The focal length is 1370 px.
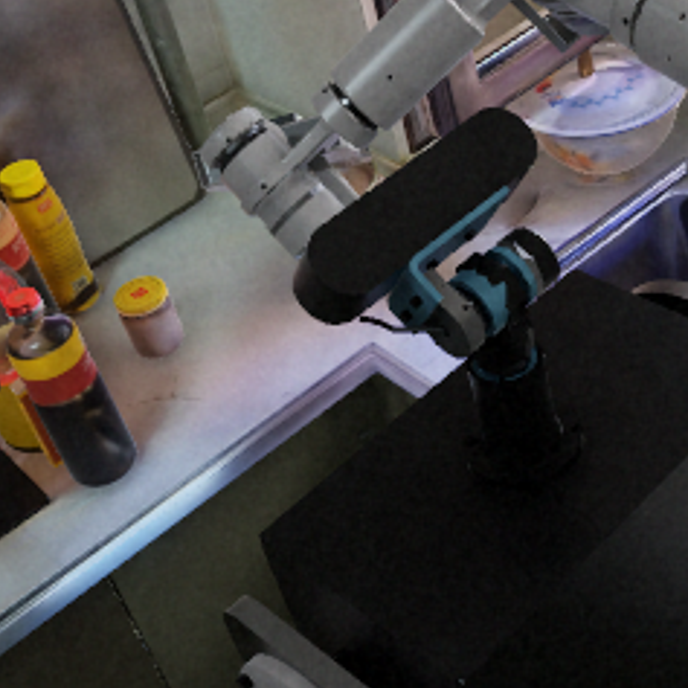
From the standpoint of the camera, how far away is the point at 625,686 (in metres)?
0.82

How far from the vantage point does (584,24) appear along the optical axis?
3.967 feet

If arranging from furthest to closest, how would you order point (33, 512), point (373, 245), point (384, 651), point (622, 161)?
1. point (622, 161)
2. point (33, 512)
3. point (384, 651)
4. point (373, 245)

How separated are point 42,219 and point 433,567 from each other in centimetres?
115.2

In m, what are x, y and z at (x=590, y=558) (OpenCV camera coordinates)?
(0.132, 0.115, 0.734)

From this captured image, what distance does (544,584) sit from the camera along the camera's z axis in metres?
0.72

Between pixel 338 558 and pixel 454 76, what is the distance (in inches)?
36.17

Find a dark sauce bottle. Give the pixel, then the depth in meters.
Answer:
(85, 436), 1.561 meters

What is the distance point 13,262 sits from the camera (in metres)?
1.73

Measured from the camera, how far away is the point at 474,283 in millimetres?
709

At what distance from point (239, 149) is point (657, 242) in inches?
31.39

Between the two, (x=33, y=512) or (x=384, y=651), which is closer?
(x=384, y=651)

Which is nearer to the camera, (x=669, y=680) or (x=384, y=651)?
(x=384, y=651)

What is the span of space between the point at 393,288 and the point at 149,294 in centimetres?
103.7

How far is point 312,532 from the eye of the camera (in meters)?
0.79

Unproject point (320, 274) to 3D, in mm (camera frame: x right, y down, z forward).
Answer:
(-11, -35, 688)

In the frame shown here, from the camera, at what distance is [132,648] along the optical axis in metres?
1.69

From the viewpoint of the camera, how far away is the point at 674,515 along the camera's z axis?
781 mm

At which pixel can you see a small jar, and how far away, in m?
[166, 338], 1.755 m
